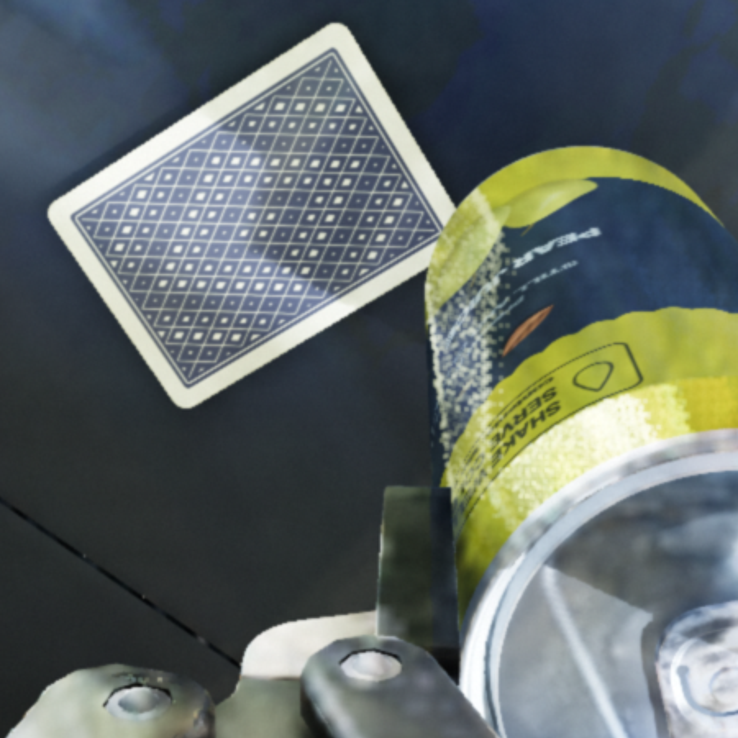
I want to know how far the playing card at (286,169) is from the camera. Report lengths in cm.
About 36.8 cm.

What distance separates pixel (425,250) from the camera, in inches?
Around 14.7 in.

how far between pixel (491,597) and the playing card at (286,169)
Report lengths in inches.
Roughly 9.5 in in a straight line.

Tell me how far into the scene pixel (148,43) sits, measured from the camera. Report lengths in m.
It's about 0.362 m away.

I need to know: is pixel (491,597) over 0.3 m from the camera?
No

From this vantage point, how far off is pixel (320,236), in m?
About 0.373 m from the camera.

